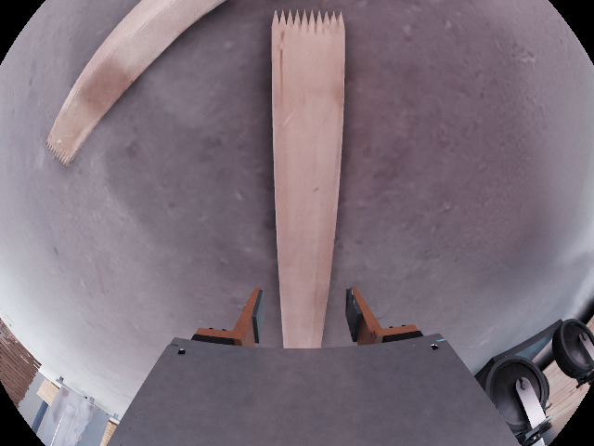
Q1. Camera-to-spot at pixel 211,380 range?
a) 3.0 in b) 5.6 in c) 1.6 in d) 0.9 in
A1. a

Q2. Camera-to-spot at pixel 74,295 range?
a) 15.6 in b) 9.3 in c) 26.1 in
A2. b

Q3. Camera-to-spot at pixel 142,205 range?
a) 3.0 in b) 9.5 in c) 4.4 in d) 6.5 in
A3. d

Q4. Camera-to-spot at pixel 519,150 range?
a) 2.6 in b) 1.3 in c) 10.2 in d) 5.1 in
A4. d

